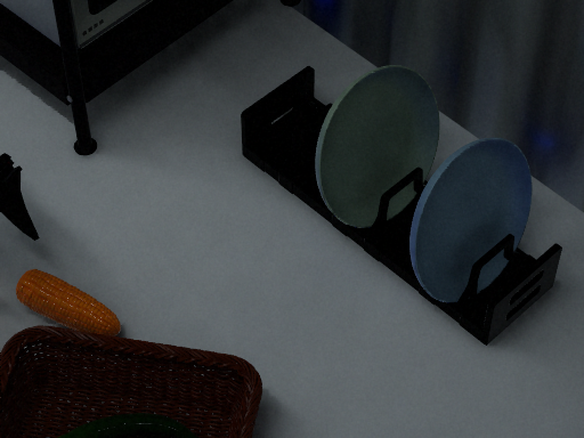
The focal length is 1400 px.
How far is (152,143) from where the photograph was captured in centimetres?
181.1

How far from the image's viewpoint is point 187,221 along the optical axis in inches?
68.06

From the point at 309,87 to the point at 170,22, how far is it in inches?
7.72

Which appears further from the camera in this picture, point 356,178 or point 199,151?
point 199,151

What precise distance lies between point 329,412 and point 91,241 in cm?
37.4

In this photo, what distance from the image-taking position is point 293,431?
1.542 m

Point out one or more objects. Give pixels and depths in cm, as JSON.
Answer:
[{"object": "light blue plate", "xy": [464, 215], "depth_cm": 161.6}, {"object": "light green plate", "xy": [394, 132], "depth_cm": 169.6}, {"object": "yellow orange corn", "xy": [76, 308], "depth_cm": 159.4}, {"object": "metal shelf rack", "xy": [169, 24], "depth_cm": 178.8}]

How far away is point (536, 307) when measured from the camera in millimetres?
1647

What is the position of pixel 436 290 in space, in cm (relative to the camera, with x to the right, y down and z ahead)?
(16.6, 8.2, 161.0)

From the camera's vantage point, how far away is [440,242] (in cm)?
160.3

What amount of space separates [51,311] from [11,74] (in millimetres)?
427

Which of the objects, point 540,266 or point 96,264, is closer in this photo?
point 540,266

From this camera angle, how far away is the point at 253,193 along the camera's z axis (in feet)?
5.767

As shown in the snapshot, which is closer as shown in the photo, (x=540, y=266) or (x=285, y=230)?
(x=540, y=266)

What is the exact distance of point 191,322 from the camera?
163.4cm

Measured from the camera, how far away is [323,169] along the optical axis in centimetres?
163.2

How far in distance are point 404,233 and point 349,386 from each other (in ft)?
0.745

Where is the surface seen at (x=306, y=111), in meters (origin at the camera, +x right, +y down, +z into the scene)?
(0.019, -0.141, 1.832)
